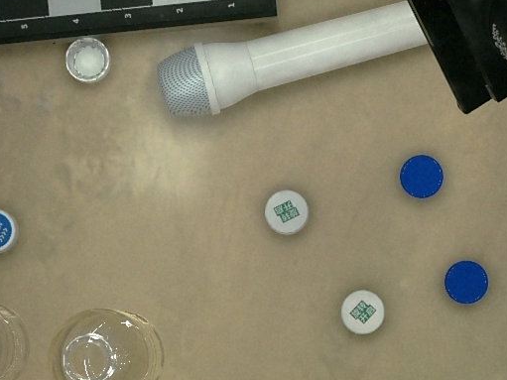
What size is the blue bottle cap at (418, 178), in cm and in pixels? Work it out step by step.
Physical size ≈ 3.0 cm
Opposite edges: (405, 192), (436, 161)
Size in the image = √((436 − 405)² + (192 − 161)²) = 44 px
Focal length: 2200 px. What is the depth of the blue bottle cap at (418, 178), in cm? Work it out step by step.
Depth = focal length × physical size / size in the image = 2200 × 3.0 / 44 = 150.0 cm
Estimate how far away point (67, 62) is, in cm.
150.7
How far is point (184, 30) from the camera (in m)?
1.516
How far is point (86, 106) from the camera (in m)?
1.517
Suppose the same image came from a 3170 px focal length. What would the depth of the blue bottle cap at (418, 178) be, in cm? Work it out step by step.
Depth = focal length × physical size / size in the image = 3170 × 3.0 / 44 = 216.1 cm
